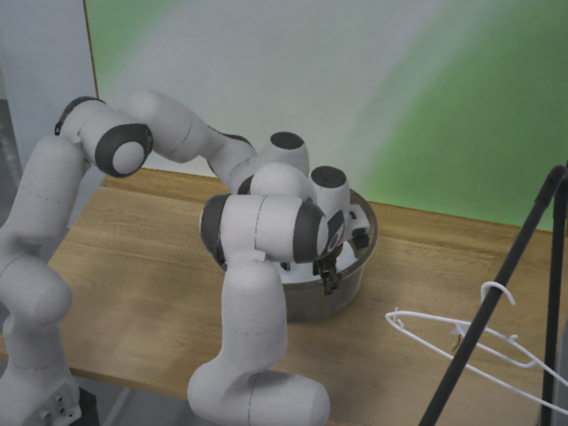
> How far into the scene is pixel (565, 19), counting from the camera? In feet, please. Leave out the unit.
11.0
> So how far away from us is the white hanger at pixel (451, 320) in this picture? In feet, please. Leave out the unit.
8.4
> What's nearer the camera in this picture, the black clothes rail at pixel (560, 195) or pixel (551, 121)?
black clothes rail at pixel (560, 195)
